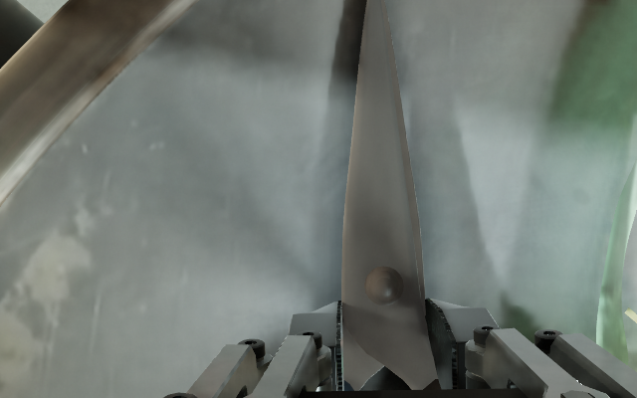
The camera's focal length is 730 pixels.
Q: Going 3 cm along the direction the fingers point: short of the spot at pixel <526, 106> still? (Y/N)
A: N
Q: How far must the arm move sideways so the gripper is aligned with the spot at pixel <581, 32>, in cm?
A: 6.6 cm right
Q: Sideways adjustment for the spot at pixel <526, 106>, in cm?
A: 4.7 cm right
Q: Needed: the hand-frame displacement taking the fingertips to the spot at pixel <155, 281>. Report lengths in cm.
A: 7.4 cm left, then 0.7 cm up, then 0.6 cm forward
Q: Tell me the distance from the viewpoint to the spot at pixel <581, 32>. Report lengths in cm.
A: Around 24.2 cm
